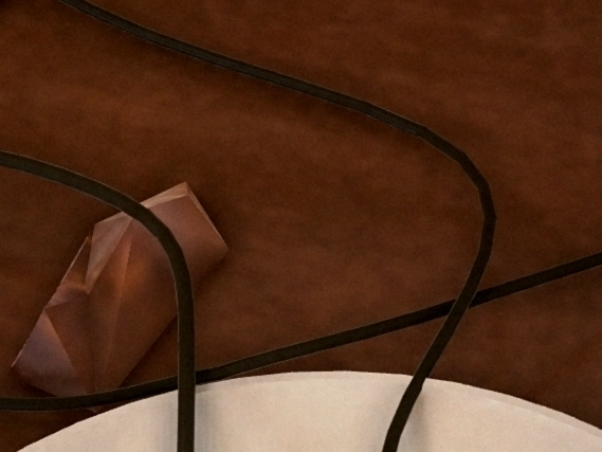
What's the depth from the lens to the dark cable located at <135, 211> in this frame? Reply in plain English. The distance between the camera and the dark cable located at <135, 211> comes out to 60.8 cm.
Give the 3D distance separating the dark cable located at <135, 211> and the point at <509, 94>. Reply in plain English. The actual distance between the dark cable located at <135, 211> and the point at <509, 94> is close to 9.6 cm.
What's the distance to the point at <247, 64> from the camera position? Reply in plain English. The distance between the lens and the point at <247, 64> is 66.0 cm.
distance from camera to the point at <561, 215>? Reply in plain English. The distance between the camera and the point at <561, 215> comes out to 63.6 cm.
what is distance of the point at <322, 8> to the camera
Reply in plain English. The depth of the point at <322, 8> is 67.5 cm.
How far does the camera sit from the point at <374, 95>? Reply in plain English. The point at <374, 95> is at a depth of 66.0 cm.
